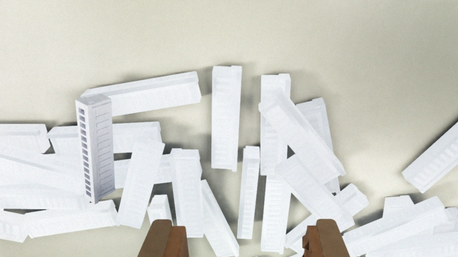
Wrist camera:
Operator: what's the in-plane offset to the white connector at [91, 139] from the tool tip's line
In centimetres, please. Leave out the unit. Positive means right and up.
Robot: (-3.9, 1.6)
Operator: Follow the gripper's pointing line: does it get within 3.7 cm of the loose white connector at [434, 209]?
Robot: no
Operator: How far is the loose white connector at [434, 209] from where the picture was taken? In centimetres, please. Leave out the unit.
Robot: 11.1
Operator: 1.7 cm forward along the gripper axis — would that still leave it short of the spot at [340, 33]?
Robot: yes
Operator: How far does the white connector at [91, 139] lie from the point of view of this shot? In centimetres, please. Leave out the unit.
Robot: 9.6
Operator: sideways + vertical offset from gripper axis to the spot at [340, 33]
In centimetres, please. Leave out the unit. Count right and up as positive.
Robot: (2.4, 4.0)
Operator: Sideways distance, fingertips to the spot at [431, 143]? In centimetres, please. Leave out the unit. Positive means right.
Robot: 5.5
